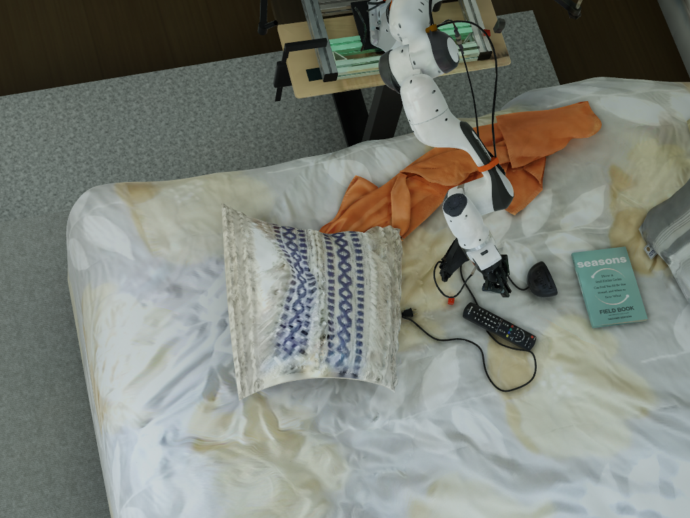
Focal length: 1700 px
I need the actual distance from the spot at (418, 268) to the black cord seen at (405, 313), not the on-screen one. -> roughly 0.15 m
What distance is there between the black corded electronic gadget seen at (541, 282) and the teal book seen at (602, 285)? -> roughly 0.18 m
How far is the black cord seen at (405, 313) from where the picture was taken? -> roughly 4.68 m
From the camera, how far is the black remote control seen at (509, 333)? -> roughly 4.68 m
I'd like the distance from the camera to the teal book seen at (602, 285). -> roughly 4.78 m
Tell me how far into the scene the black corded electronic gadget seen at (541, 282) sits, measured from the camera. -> roughly 4.74 m
